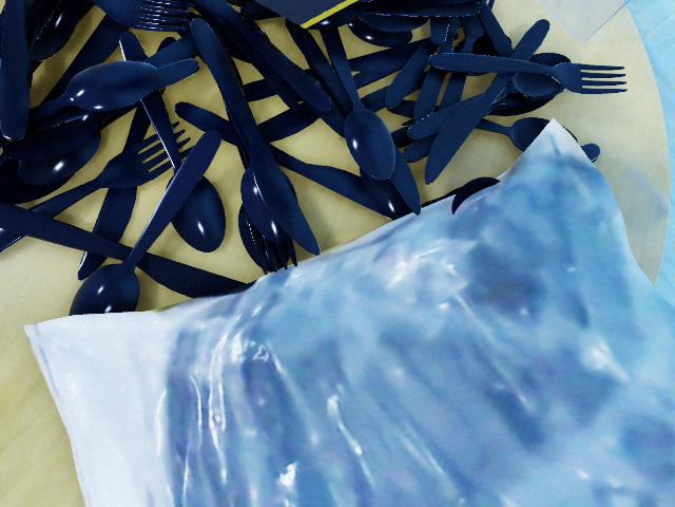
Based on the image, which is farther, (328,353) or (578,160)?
(578,160)

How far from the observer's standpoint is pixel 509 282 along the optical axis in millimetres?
226

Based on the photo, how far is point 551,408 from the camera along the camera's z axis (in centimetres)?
20.4

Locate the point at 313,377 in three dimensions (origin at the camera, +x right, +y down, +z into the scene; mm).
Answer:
(-11, 56, 199)

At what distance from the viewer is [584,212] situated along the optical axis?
26.1 cm

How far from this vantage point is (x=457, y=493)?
192 mm

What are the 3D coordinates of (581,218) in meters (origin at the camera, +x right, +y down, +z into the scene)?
(0.143, -0.021, 0.259)

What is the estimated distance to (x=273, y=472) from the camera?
0.633 ft

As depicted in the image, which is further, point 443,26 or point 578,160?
point 443,26

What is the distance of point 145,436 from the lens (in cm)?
21.5

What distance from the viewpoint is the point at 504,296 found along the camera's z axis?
22.3 cm

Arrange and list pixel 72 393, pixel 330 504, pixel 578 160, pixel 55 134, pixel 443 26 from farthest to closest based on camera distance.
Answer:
pixel 443 26 > pixel 578 160 > pixel 55 134 > pixel 72 393 > pixel 330 504

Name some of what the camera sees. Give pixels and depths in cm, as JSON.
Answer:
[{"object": "dark knife", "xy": [78, 241], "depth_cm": 23.8}, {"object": "dark spoon", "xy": [203, 219], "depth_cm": 25.3}]

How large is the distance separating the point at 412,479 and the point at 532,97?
26.5cm

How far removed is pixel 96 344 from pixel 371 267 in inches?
5.55

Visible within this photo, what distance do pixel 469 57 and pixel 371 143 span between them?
0.10m

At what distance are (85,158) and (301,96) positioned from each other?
130mm

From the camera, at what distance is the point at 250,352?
205 millimetres
